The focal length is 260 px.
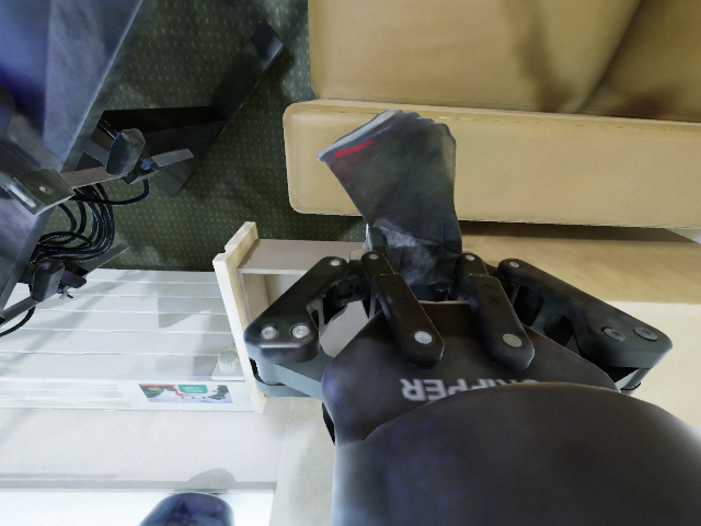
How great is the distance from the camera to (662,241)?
18.72 inches

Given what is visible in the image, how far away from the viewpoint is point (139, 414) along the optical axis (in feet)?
2.167

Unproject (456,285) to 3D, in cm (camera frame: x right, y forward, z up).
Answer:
(5.2, 13.1, -1.1)

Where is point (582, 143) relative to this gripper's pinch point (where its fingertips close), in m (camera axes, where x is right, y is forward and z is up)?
(0.197, 0.092, 0.105)

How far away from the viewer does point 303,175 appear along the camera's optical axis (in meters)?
0.278

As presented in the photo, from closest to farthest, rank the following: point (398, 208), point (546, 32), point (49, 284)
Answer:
point (398, 208)
point (49, 284)
point (546, 32)

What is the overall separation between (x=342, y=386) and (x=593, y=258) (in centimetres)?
51.3

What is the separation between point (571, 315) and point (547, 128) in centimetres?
24.5

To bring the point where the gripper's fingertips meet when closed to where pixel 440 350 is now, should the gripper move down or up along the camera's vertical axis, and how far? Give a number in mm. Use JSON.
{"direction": "down", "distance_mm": 39}

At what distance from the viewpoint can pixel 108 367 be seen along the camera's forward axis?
62.7cm

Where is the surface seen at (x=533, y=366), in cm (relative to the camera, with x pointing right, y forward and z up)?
(5.3, 7.6, -3.0)

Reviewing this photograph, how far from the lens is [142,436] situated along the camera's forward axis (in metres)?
0.620

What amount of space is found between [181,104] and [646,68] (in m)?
1.097

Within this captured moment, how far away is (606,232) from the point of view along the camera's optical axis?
0.499m

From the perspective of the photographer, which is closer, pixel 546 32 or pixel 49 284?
pixel 49 284

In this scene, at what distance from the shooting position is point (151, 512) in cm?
47.3

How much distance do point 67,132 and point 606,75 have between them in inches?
28.86

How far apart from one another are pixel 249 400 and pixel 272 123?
827 millimetres

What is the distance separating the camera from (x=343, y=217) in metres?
1.047

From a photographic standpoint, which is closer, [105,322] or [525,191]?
[525,191]

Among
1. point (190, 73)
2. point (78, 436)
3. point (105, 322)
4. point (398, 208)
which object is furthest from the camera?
point (190, 73)

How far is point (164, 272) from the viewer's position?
3.140 ft

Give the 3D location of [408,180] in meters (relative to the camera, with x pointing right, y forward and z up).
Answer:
(0.034, 0.156, 0.049)

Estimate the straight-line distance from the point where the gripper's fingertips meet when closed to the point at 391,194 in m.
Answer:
0.030

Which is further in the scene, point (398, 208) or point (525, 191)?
point (525, 191)

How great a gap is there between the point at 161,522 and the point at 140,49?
1140 mm

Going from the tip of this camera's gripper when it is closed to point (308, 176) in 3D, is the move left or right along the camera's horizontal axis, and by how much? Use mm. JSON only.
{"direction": "left", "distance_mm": 79}
